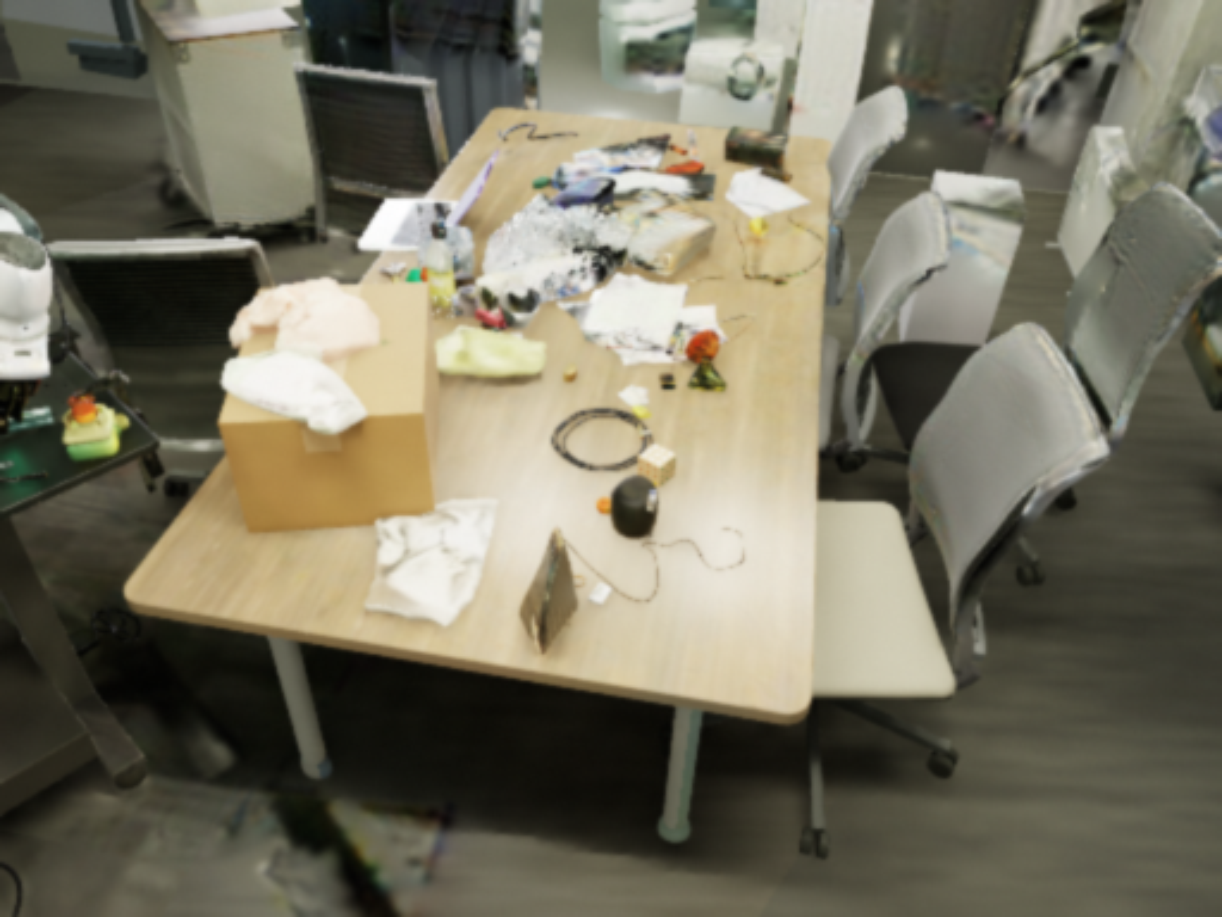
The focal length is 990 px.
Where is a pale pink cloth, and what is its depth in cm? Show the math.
Pixel: (311, 321)
Opposite edges: (233, 319), (379, 319)
Span in pixels = 379 - 233 = 146 px
Physical span: about 27.1 cm
Distance from the camera = focal length * physical span / span in pixels = 990 * 27.1 / 146 = 183.8 cm
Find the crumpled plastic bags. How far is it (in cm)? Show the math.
Pixel: (578, 256)
Opposite edges: (501, 228), (618, 267)
Span in pixels = sqrt((618 - 501)^2 + (267 - 228)^2) = 123 px
Physical span: about 32.6 cm
Distance from the camera = focal length * physical span / span in pixels = 990 * 32.6 / 123 = 262.4 cm
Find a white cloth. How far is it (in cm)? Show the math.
Pixel: (437, 543)
Opposite edges: (377, 551), (484, 564)
Span in pixels = sqrt((484 - 377)^2 + (564 - 551)^2) = 108 px
Physical span: about 19.8 cm
Distance from the camera = focal length * physical span / span in pixels = 990 * 19.8 / 108 = 181.5 cm
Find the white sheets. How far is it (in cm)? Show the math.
Pixel: (655, 314)
Opposite edges: (599, 294), (677, 316)
Span in pixels = sqrt((677 - 599)^2 + (316 - 294)^2) = 81 px
Physical span: about 20.6 cm
Distance from the camera = focal length * physical span / span in pixels = 990 * 20.6 / 81 = 251.8 cm
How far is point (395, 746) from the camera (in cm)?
235.6
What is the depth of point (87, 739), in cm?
209.8
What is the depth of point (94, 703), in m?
2.257
